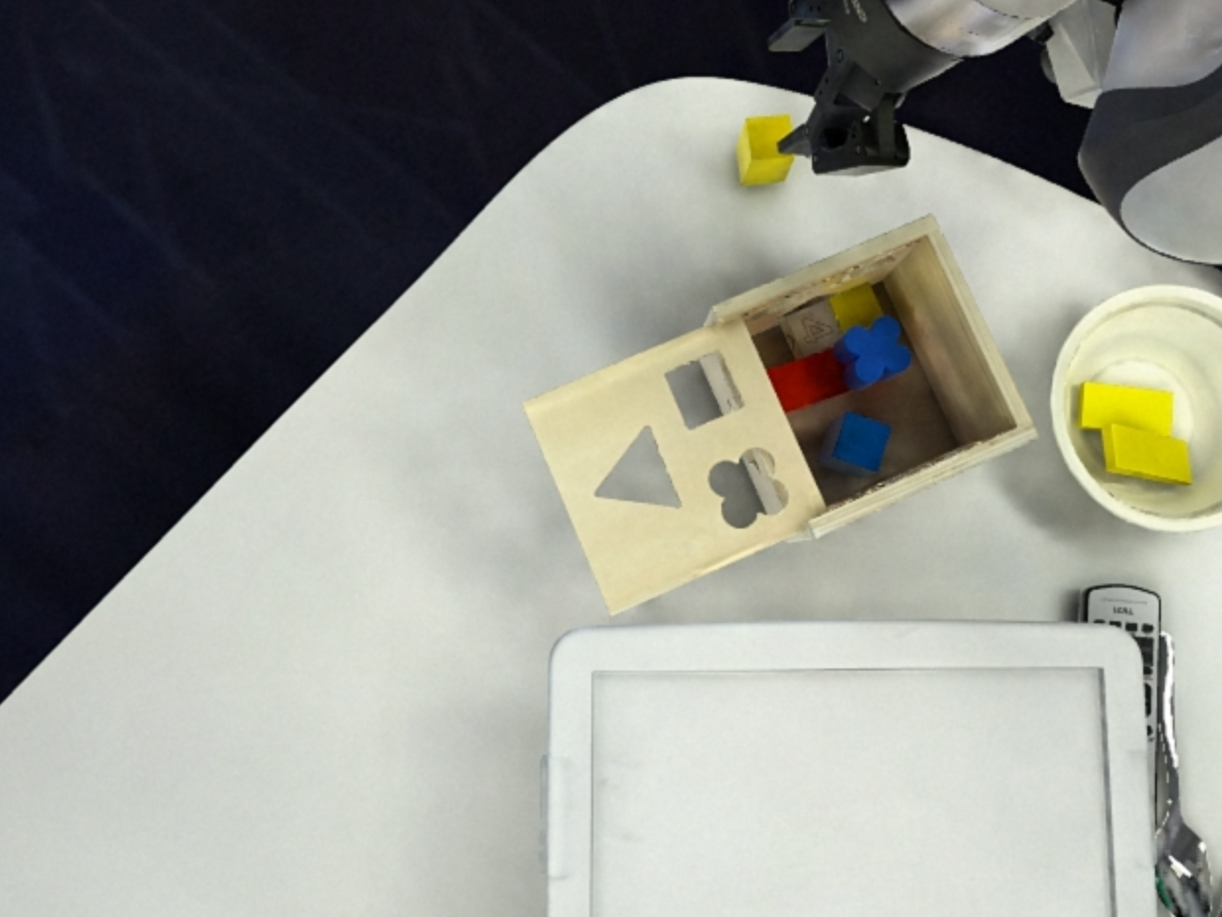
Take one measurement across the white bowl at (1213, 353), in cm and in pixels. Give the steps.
Actual size ≈ 15.5 cm
Edges: (1172, 283), (1172, 531)
Size in the image = 531 - 283 = 248 px
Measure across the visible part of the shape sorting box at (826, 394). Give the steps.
Actual size ≈ 25.6 cm
Edges: (565, 507), (987, 326)
Size in the image = sqrt((987 - 565)^2 + (507 - 326)^2) = 459 px
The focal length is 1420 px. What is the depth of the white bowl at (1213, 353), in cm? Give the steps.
Distance = focal length * actual size / size in the image = 1420 * 15.5 / 248 = 88.8 cm
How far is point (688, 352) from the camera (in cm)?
79.9
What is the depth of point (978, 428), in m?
0.864
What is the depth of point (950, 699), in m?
0.790
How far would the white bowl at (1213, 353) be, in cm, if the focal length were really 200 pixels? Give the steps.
Distance = focal length * actual size / size in the image = 200 * 15.5 / 248 = 12.5 cm
